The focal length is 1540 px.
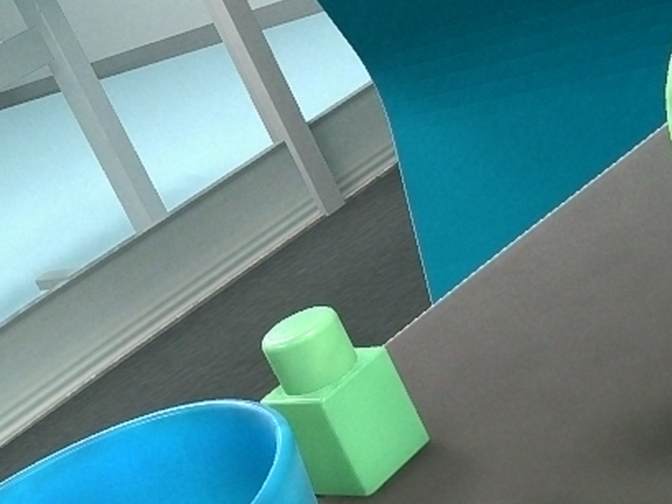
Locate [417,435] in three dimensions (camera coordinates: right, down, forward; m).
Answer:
(0.025, 0.057, 0.480)

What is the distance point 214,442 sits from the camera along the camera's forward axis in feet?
0.79

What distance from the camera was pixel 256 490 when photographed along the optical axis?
24.0 cm

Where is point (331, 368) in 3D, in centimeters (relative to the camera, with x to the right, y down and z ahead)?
(-0.1, 3.5, 46.5)

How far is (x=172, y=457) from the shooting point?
248mm

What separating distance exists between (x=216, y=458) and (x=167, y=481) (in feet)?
0.04

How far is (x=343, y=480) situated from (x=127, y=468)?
8.86 inches

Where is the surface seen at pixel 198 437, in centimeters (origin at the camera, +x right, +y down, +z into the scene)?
(-2.2, 2.9, 24.3)

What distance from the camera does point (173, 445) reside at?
24.7 cm

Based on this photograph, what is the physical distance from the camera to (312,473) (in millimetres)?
480

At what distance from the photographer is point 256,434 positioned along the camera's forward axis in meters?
0.23

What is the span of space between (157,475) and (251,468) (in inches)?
0.77

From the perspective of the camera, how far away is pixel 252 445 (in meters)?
0.23

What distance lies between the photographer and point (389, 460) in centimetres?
47.1

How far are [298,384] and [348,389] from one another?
1.5cm

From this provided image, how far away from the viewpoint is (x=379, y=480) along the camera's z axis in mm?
468
